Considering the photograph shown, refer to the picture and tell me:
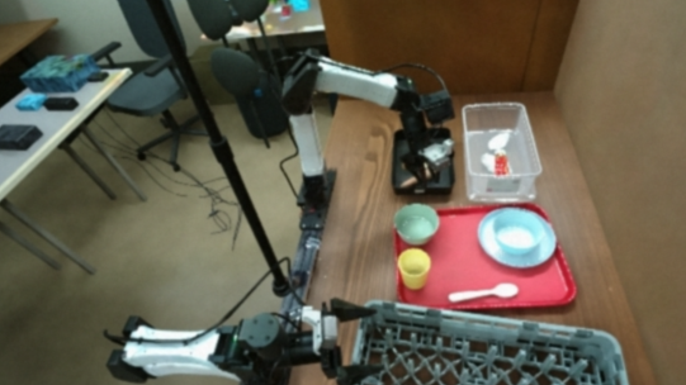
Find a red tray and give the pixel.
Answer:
[448,258]

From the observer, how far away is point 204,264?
81.07 inches

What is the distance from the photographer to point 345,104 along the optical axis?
1.518 meters

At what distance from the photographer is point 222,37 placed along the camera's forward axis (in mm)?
2038

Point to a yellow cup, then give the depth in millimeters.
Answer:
(410, 260), 929 millimeters

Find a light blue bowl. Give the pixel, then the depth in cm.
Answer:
(507, 224), 99.2 cm

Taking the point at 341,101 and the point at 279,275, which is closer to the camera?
the point at 279,275

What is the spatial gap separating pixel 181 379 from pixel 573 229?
5.412ft

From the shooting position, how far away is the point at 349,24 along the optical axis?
4.271 feet

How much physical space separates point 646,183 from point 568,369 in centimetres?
41.6

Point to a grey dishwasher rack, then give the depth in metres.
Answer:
(595, 348), 0.725 metres

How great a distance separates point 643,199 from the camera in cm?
77.2

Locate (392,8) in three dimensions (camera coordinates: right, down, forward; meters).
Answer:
(0.163, -0.602, 1.238)

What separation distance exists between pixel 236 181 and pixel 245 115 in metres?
1.928

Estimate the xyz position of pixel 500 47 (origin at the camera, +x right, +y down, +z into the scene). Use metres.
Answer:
(0.536, -0.493, 1.276)

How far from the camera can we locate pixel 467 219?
103.8cm

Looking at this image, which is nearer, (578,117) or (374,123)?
(578,117)

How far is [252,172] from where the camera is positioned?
98.47 inches

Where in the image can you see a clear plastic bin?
[528,170]

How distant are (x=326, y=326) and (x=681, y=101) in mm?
739

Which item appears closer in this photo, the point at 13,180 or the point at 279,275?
the point at 279,275

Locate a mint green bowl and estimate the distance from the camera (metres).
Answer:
(412, 224), 1.052 metres

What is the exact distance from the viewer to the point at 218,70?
7.124ft
